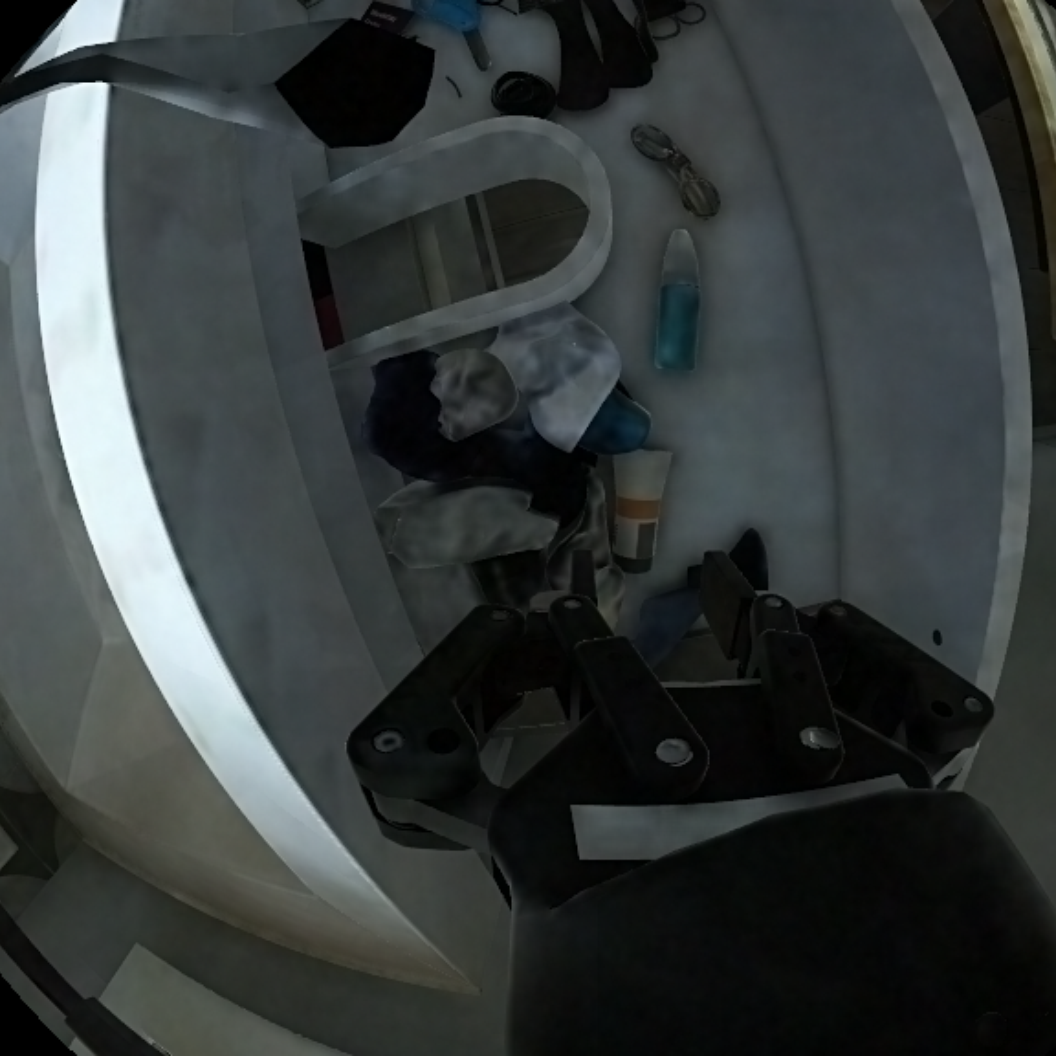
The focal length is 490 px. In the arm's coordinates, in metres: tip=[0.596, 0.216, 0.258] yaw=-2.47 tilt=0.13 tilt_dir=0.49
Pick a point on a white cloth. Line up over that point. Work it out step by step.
White cloth: pixel (587, 371)
Going straight down, the gripper lands at: (635, 468)
Offset right in the picture ≈ -0.032 m
Offset up in the picture ≈ 0.065 m
Picture right, in the arm's axes = (cos(yaw), sin(yaw)) = (cos(-2.47), sin(-2.47)) = (-0.783, -0.622)
Picture up, in the arm's axes = (-sin(yaw), cos(yaw)) = (0.622, -0.783)
Move = offset right · picture right + offset up · picture up = -0.032 · (-0.783, -0.622) + 0.065 · (0.622, -0.783) = (0.065, -0.031) m
Target = tip + move = (0.596, 0.216) + (0.065, -0.031) = (0.661, 0.185) m
Distance to move = √(0.065² + (-0.031)²) = 0.072 m
Lined up before moving (within 0.02 m)? 0.072 ≥ 0.02, so no
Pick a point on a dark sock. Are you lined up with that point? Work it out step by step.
Dark sock: pixel (536, 461)
Going straight down, the gripper lands at: (635, 468)
Offset right in the picture ≈ -0.064 m
Offset up in the picture ≈ 0.006 m
Picture right, in the arm's axes = (cos(yaw), sin(yaw)) = (cos(-2.47), sin(-2.47)) = (-0.783, -0.622)
Picture up, in the arm's axes = (-sin(yaw), cos(yaw)) = (0.622, -0.783)
Move = offset right · picture right + offset up · picture up = -0.064 · (-0.783, -0.622) + 0.006 · (0.622, -0.783) = (0.054, 0.035) m
Target = tip + move = (0.596, 0.216) + (0.054, 0.035) = (0.650, 0.251) m
Distance to move = √(0.054² + 0.035²) = 0.064 m
Lined up (within 0.02 m)? 0.064 ≥ 0.02, so no
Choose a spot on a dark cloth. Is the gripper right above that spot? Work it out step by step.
Dark cloth: pixel (407, 400)
Going straight down, the gripper lands at: (635, 468)
Offset right in the picture ≈ -0.143 m
Offset up in the picture ≈ 0.046 m
Picture right, in the arm's axes = (cos(yaw), sin(yaw)) = (cos(-2.47), sin(-2.47)) = (-0.783, -0.622)
Picture up, in the arm's axes = (-sin(yaw), cos(yaw)) = (0.622, -0.783)
Move = offset right · picture right + offset up · picture up = -0.143 · (-0.783, -0.622) + 0.046 · (0.622, -0.783) = (0.141, 0.053) m
Target = tip + move = (0.596, 0.216) + (0.141, 0.053) = (0.737, 0.269) m
Distance to move = √(0.141² + 0.053²) = 0.151 m
Lined up (within 0.02 m)? 0.151 ≥ 0.02, so no
